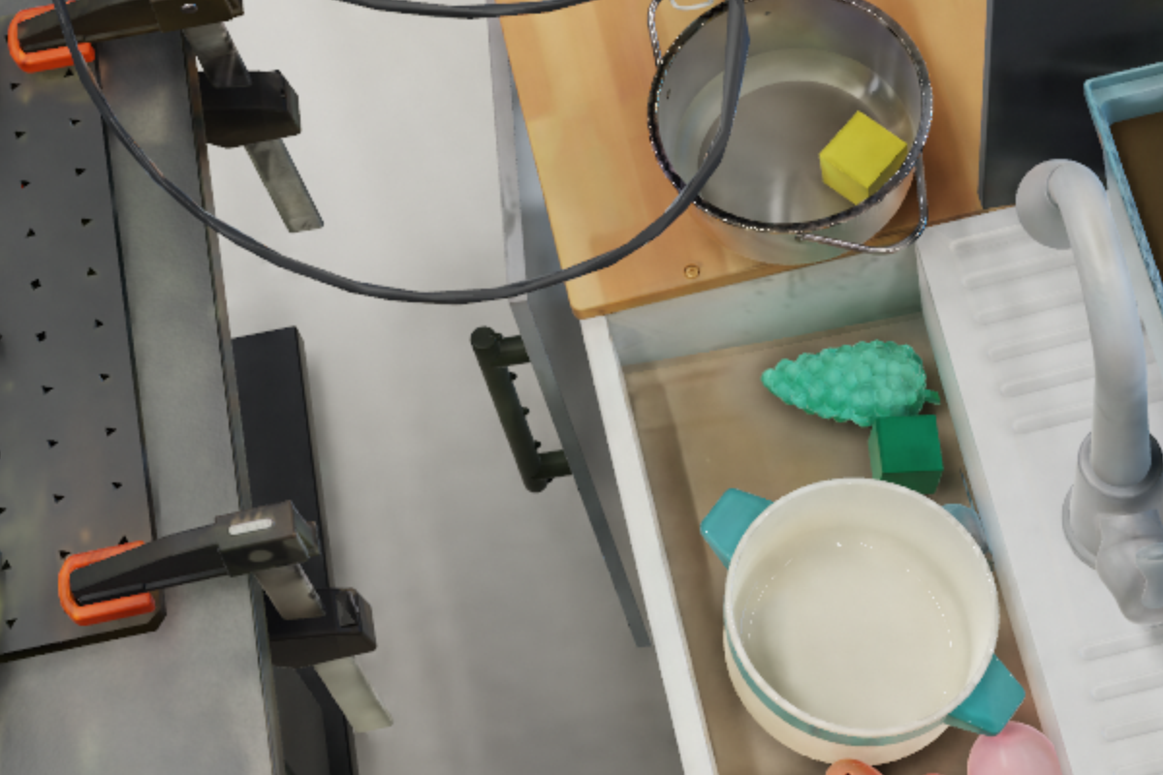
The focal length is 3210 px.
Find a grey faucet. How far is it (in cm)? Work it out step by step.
Location: (1121, 456)
Edge pixels: (1049, 161), (1143, 478)
Span in the image = sqrt((1143 - 1049)^2 + (478 - 161)^2) = 331 px
Actual span: about 14.3 cm
Distance = focal length * actual span / span in the image = 3210 * 14.3 / 331 = 138.7 cm
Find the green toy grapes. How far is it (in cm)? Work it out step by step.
Location: (830, 392)
Edge pixels: (781, 400), (924, 371)
Span in the image = sqrt((924 - 781)^2 + (400 - 371)^2) = 146 px
Actual span: about 7.1 cm
Distance = focal length * actual span / span in the image = 3210 * 7.1 / 146 = 156.1 cm
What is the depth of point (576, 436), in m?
1.681
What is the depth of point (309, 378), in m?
2.153
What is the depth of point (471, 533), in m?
2.080
